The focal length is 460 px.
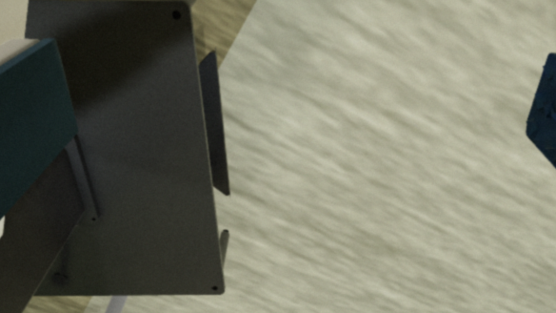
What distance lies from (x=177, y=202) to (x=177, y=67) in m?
0.248

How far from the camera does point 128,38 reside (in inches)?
25.37

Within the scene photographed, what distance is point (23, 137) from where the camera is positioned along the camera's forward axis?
0.080m

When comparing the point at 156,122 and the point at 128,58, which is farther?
the point at 156,122

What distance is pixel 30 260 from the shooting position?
0.641 metres

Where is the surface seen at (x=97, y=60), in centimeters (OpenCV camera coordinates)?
(-25.5, -13.6, 66.4)

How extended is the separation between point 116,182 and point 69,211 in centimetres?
8.1

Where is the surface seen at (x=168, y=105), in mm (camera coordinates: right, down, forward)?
(-163, -77, 698)

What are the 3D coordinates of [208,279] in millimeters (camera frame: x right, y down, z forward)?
(-132, 235, 898)

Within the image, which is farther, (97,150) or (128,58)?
(97,150)

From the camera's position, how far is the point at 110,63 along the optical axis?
2.183 feet

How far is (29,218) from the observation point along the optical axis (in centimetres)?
63.6

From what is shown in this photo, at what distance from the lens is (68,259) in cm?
88.0

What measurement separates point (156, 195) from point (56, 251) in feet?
0.550

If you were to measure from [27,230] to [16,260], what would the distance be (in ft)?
0.136

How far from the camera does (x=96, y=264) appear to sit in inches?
34.87

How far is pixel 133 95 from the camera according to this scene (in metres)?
0.692

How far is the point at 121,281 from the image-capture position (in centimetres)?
90.9

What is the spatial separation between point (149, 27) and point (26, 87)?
59.2 centimetres

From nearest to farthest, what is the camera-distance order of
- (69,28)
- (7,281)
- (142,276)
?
(7,281)
(69,28)
(142,276)

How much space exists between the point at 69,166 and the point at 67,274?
0.891 ft

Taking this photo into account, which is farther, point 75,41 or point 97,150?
point 97,150

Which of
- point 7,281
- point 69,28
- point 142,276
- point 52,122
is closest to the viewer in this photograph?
point 52,122
